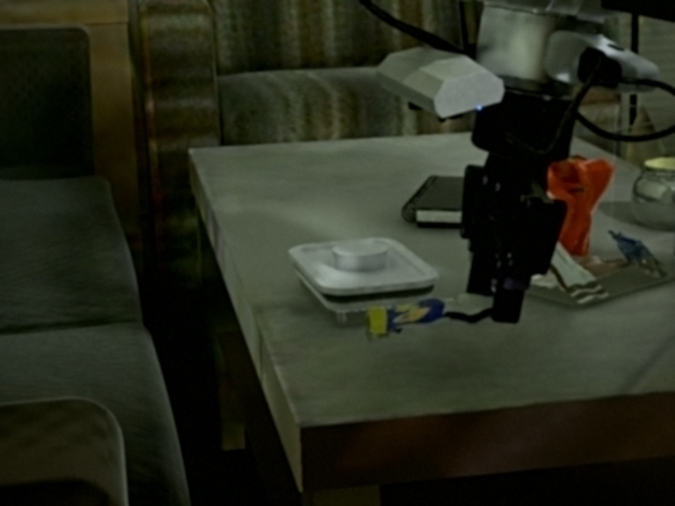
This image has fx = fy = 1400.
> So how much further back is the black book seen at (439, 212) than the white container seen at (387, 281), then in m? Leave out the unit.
0.32
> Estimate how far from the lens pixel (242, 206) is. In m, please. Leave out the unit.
1.63
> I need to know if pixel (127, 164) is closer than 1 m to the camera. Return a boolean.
False
